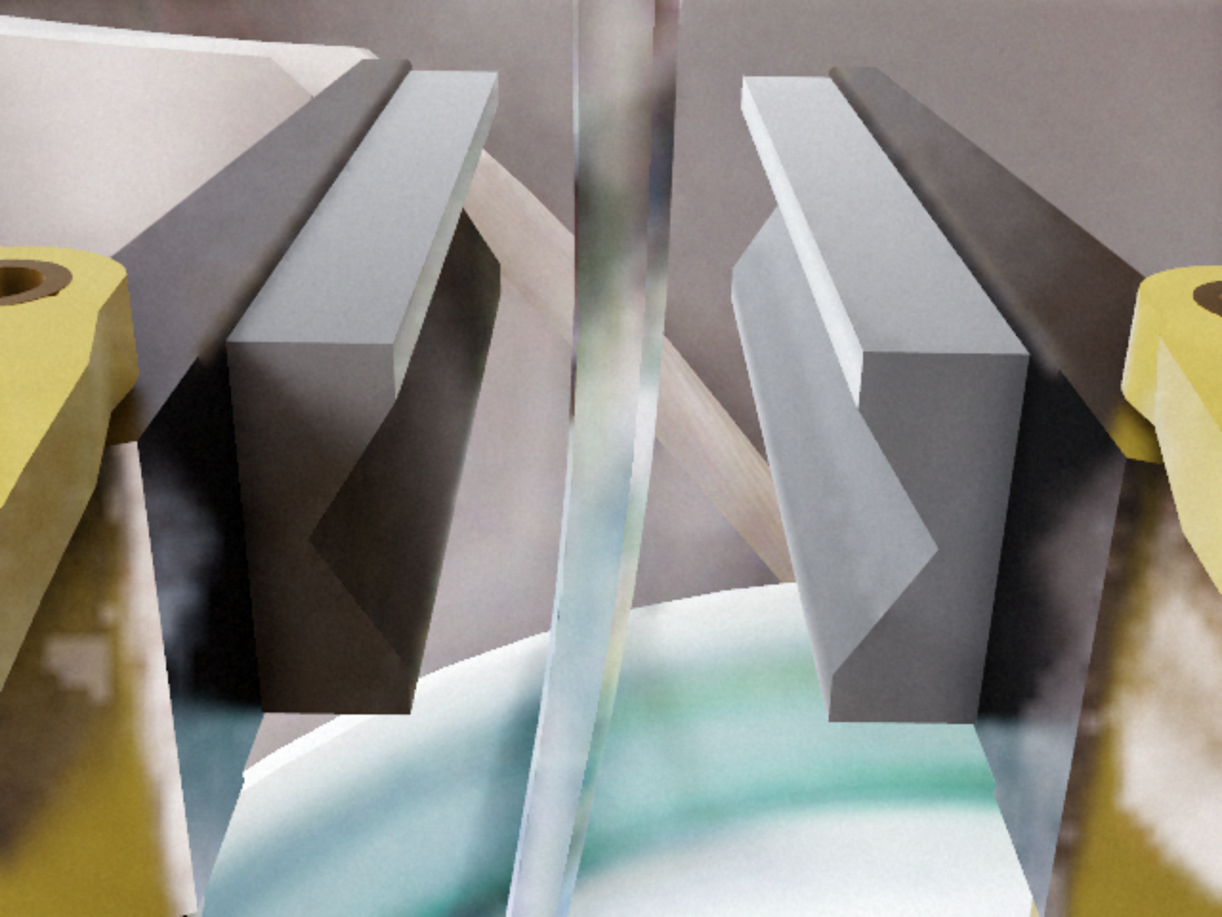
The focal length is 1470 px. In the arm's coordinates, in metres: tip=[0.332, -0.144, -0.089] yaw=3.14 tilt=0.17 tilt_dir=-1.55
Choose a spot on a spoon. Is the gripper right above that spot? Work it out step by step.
Spoon: at (610, 41)
Where the gripper would land: (618, 188)
Error right in the picture ≈ -0.001 m
Error up in the picture ≈ 0.012 m
Picture right, in the arm's axes = (cos(yaw), sin(yaw)) = (cos(3.14), sin(3.14)) = (-1.000, 0.002)
Picture up, in the arm's axes = (-sin(yaw), cos(yaw)) = (-0.002, -1.000)
Move = error right × picture right + error up × picture up = -0.001 × (-1.000, 0.002) + 0.012 × (-0.002, -1.000) = (0.001, -0.012) m
Goal = tip + move = (0.332, -0.144) + (0.001, -0.012) = (0.333, -0.156) m
Distance to move = √(0.001² + (-0.012)²) = 0.012 m
Lined up (within 0.02 m)? 0.012 < 0.02, so yes
